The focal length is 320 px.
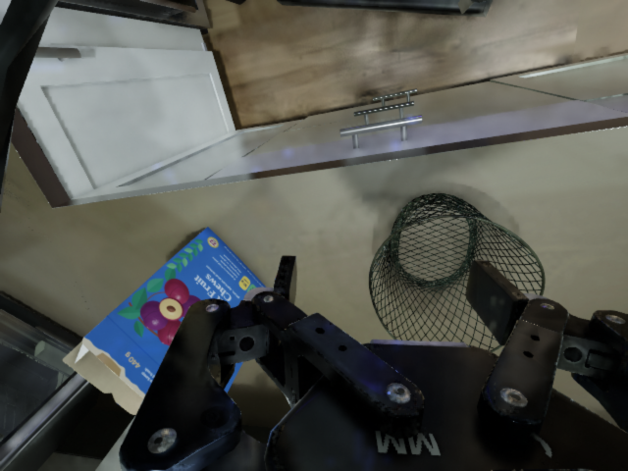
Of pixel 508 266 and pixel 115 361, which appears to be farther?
pixel 508 266

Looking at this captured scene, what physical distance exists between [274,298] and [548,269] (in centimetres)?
45.0

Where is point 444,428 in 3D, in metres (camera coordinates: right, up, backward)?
(0.029, -0.043, -0.070)

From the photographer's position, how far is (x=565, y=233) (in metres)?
0.395

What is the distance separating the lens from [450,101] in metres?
0.765

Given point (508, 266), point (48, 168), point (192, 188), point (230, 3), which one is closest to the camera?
point (508, 266)

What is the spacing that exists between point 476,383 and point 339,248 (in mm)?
396

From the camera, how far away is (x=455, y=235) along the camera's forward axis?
16.72 inches

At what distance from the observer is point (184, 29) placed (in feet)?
3.404

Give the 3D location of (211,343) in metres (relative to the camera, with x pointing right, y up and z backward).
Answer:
(-0.030, -0.032, -0.093)

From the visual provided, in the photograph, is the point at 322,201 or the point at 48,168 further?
the point at 48,168

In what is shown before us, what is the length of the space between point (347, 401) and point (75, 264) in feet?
2.415

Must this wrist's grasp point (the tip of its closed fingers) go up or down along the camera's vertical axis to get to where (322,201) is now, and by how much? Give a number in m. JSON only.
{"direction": "up", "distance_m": 0.064}

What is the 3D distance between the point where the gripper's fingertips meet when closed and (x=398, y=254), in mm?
299

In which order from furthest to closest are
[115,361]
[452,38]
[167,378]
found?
1. [452,38]
2. [115,361]
3. [167,378]

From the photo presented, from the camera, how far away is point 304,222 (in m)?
0.469

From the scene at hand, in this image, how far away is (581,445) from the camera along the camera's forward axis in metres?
0.067

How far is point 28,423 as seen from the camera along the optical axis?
601 millimetres

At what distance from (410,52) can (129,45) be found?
2.876 ft

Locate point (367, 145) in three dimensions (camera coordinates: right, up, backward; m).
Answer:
(0.088, 0.148, -0.523)

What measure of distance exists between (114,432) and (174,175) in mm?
724

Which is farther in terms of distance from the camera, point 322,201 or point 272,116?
point 272,116

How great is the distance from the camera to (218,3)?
1.162 metres

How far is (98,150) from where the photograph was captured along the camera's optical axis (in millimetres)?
679

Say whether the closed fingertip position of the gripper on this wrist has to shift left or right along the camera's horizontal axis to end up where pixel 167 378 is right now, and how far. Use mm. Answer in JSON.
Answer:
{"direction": "left", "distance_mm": 71}

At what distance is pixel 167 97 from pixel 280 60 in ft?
1.658

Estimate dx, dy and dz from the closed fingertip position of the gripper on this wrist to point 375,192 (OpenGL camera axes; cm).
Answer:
(4.8, 7.3, -25.2)
